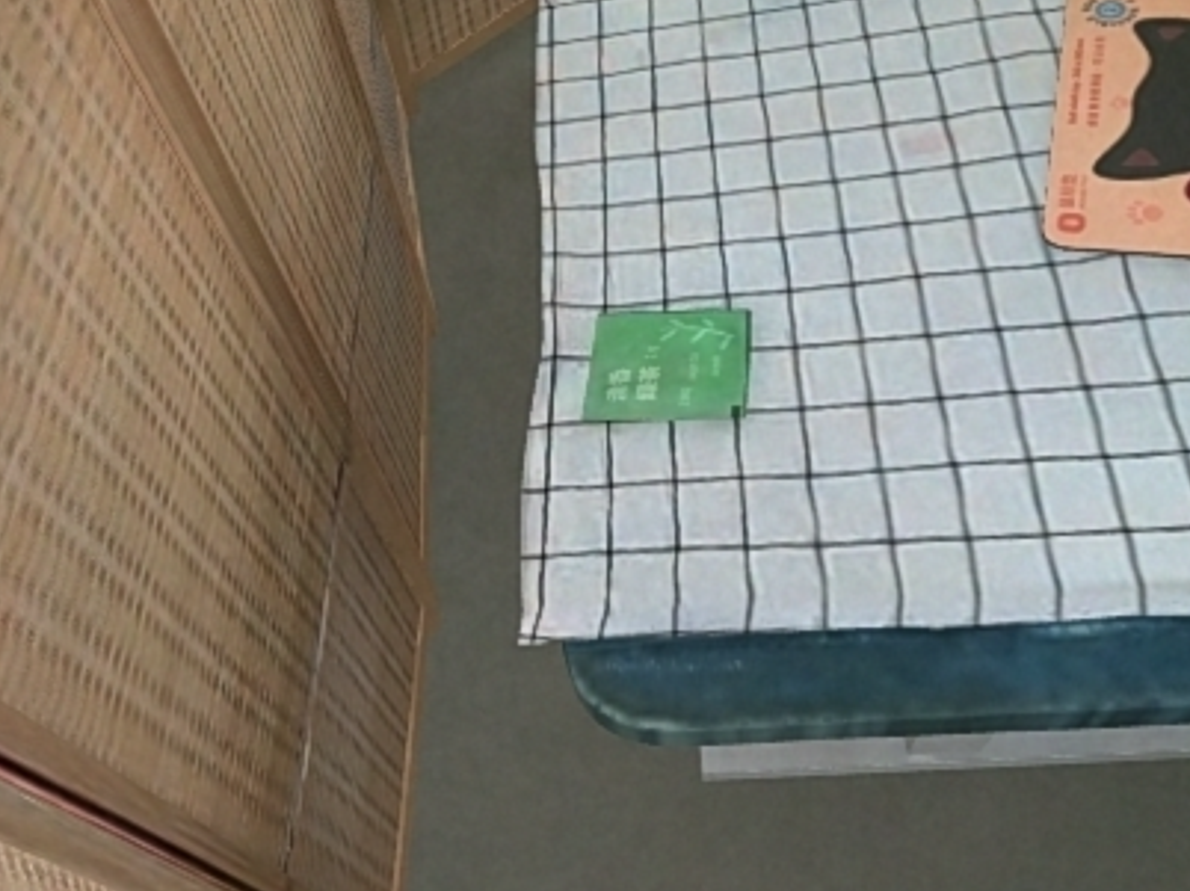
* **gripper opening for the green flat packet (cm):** 10
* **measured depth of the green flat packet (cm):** 64
